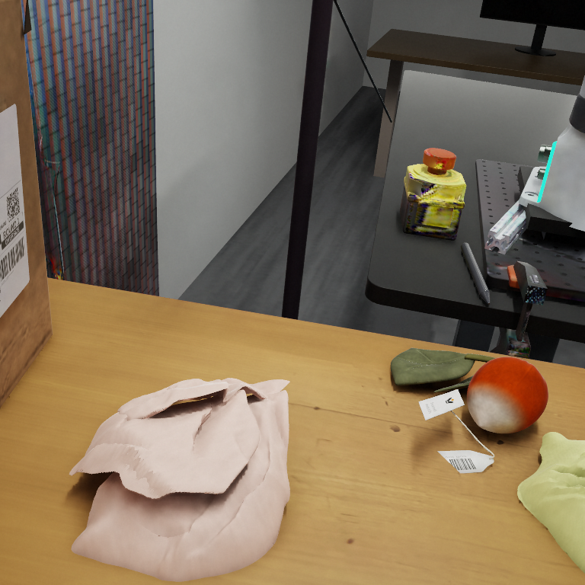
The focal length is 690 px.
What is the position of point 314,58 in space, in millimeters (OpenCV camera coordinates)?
(36, -387, 1137)

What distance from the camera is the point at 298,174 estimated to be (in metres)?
1.240

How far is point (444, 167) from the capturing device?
850 millimetres

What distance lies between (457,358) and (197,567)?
32.5 centimetres

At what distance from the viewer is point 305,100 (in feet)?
3.857

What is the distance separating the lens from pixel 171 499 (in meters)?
0.469

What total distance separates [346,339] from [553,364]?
0.212 m

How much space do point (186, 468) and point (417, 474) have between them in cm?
19.2

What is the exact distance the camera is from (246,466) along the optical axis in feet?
1.597

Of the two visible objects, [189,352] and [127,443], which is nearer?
[127,443]

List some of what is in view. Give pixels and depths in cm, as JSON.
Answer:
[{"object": "pale pink cloth", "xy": [173, 461], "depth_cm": 46.6}, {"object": "pen", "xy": [476, 271], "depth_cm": 78.1}, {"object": "radish plush toy", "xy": [504, 396], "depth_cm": 56.9}, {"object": "stop button", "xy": [434, 195], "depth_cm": 84.5}]

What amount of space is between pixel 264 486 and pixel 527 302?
0.366 metres

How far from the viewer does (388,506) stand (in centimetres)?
51.5

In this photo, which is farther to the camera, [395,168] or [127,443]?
[395,168]

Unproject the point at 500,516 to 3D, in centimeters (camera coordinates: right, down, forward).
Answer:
(15.6, 16.8, 51.5)

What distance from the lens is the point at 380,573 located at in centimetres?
46.2

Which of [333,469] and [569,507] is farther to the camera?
[333,469]

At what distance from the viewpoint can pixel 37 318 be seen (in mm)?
629
